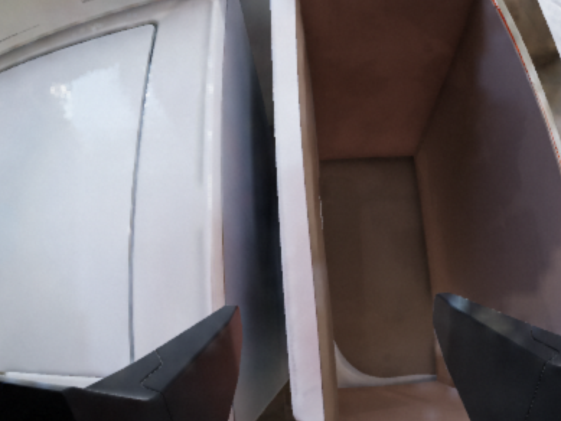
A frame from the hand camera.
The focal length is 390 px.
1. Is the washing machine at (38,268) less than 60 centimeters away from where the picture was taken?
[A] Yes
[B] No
[A]
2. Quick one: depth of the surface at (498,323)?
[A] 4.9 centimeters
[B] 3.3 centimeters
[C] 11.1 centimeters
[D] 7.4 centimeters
[D]
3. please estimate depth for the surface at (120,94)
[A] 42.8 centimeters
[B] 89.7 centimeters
[A]
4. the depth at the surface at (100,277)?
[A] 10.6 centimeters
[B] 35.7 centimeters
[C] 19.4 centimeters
[B]
